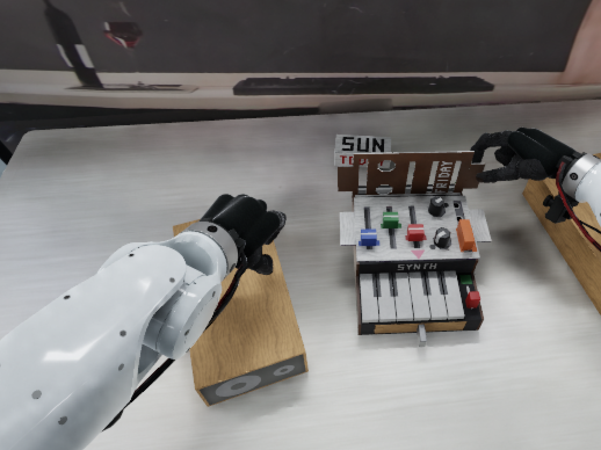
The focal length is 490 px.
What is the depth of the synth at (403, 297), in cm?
75.4
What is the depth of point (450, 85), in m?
1.132
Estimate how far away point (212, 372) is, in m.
0.646
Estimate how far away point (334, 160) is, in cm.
98.3
